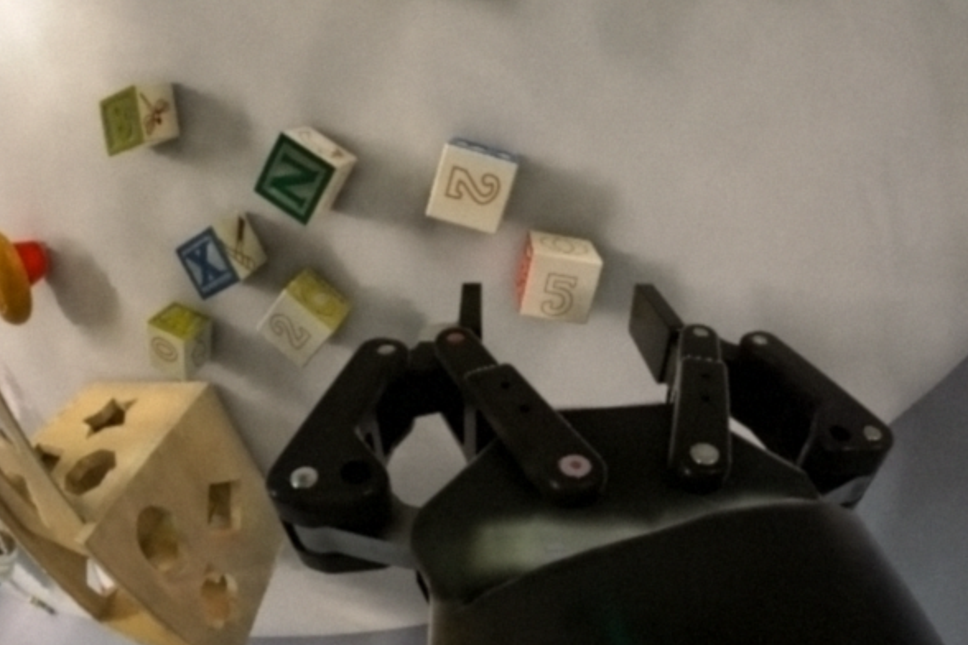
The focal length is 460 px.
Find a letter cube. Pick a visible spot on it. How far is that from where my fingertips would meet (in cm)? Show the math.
Where the fingertips would meet: at (555, 303), depth ≈ 17.5 cm
Letter cube: at (460, 188), depth ≈ 17.7 cm
Ahead = object depth - fingertip depth = 17.7 - 17.5 = 0.2 cm
Right of the fingertips ≈ -3.7 cm
Down from the fingertips ≈ -4.5 cm
Total distance = sqrt(ahead^2 + right^2 + down^2) = sqrt(0.2^2 + (-3.7)^2 + (-4.5)^2) = 5.8 cm
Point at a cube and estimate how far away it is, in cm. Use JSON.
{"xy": [544, 293], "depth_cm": 19.2}
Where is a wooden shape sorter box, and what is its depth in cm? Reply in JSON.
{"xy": [155, 440], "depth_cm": 19.0}
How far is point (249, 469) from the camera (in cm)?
26.3
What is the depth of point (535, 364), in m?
0.240
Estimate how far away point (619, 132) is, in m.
0.198
